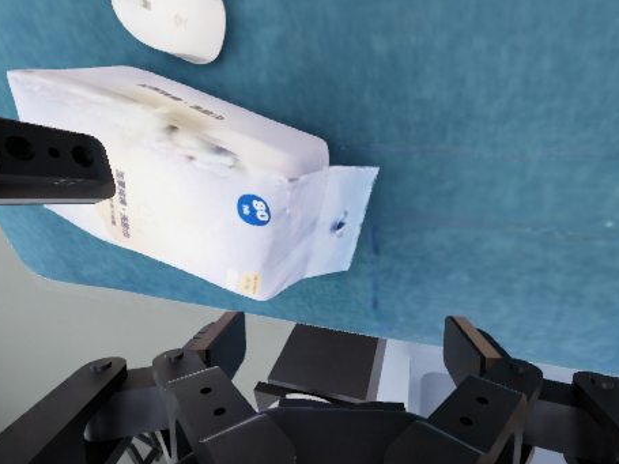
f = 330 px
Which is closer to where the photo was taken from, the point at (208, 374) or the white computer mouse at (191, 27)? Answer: the point at (208, 374)
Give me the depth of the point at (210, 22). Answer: approximately 25.1 centimetres
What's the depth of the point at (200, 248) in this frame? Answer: approximately 23.4 centimetres
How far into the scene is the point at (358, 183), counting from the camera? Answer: approximately 25.0 centimetres
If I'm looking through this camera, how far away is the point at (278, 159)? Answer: approximately 21.9 centimetres
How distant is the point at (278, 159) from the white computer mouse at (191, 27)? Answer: approximately 12.2 centimetres
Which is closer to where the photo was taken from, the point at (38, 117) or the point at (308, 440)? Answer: the point at (308, 440)
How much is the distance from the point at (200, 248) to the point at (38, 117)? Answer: approximately 13.4 centimetres
